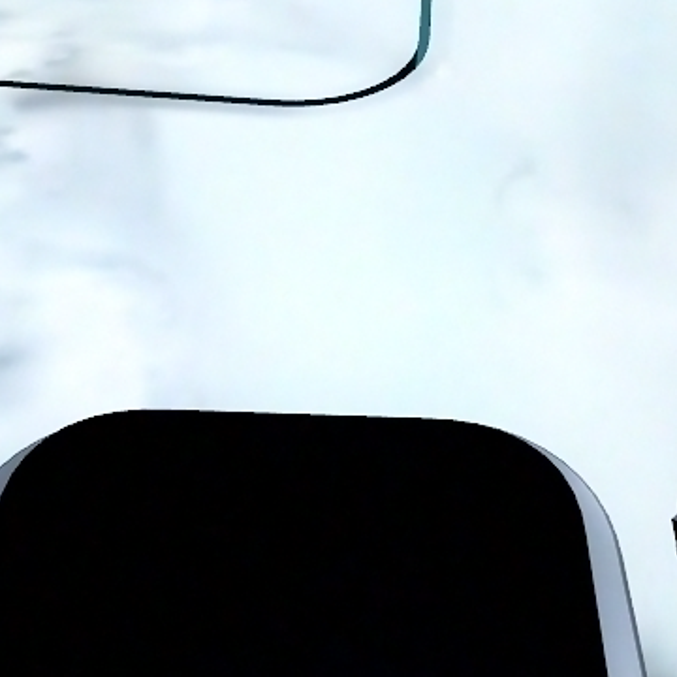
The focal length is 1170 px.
How far away from the fingertips is point column 576, row 192? Tell me briefly.
Answer: About 10.2 cm.
